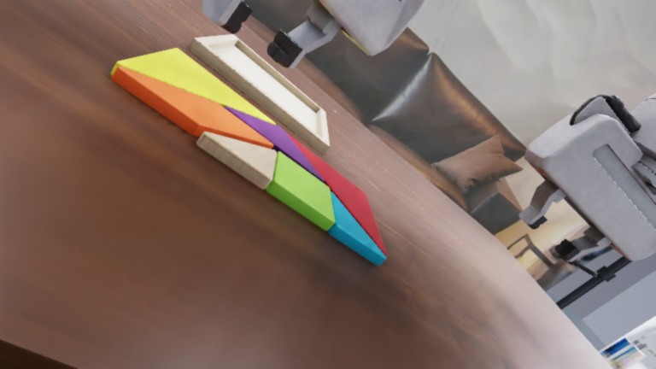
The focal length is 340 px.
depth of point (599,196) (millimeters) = 341
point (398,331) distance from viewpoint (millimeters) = 185
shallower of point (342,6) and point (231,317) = point (231,317)
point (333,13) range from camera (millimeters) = 213
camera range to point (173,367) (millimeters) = 89
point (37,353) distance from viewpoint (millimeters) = 73
